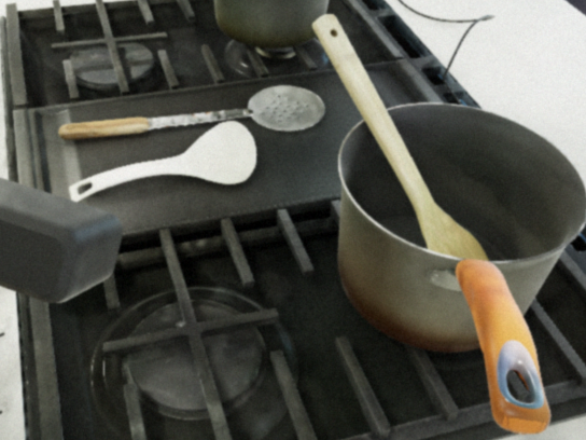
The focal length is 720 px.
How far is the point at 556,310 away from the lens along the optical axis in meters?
0.696

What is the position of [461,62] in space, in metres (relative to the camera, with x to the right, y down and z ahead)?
(0.235, -0.221, 1.008)

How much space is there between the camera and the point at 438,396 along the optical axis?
57.0cm

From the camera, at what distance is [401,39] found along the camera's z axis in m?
1.017

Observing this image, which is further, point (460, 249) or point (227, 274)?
point (227, 274)

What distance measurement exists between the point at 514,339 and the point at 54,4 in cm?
82.2

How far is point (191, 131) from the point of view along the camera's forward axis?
80.1cm

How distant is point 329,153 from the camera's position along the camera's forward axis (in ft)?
2.586

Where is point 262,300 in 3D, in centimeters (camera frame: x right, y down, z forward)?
(-3.0, 7.7, 69.1)

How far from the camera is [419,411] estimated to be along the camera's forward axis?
2.024ft

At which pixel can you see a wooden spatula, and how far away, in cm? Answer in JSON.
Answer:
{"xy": [459, 238], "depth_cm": 61.8}

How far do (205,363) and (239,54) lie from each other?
0.547 m

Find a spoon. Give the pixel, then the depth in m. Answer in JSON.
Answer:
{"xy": [293, 95], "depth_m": 0.861}

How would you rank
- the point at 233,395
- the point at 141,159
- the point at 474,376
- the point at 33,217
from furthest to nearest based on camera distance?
the point at 141,159, the point at 474,376, the point at 233,395, the point at 33,217

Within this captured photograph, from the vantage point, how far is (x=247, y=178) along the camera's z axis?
0.723 m

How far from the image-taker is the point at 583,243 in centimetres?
73.8

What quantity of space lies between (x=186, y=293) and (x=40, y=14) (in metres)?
0.575

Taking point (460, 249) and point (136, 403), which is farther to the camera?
point (460, 249)

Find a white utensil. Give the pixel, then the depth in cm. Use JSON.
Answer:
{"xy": [224, 143], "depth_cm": 76.5}

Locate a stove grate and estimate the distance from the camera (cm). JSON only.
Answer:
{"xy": [99, 4], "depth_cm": 98.4}

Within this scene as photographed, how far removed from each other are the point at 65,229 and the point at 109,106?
1.978ft
